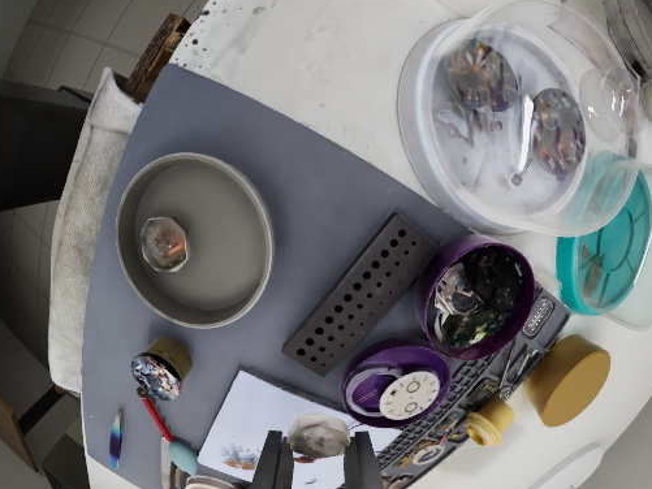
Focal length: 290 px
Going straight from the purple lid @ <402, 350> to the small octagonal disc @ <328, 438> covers 7 cm.
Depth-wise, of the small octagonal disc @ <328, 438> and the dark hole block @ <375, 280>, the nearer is the small octagonal disc.
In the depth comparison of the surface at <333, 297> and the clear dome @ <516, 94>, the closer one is the clear dome @ <516, 94>.
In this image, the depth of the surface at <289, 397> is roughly 13 cm.
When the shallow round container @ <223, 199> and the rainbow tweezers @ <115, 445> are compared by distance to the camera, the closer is the shallow round container.
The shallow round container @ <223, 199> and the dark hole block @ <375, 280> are 7 cm apart.
